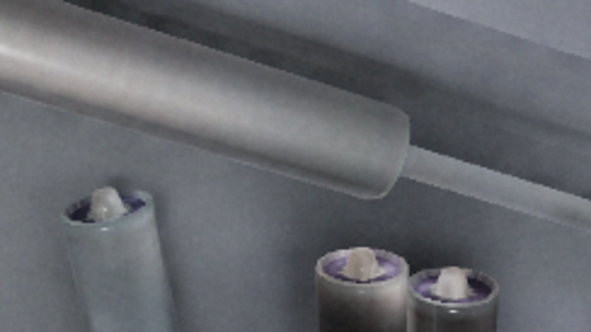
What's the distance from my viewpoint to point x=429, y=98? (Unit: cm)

about 11.0 centimetres

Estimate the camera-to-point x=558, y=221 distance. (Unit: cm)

about 11.2 centimetres

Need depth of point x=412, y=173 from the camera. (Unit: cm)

about 10.7 centimetres

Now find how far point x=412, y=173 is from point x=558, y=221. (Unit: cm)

about 1.8 centimetres

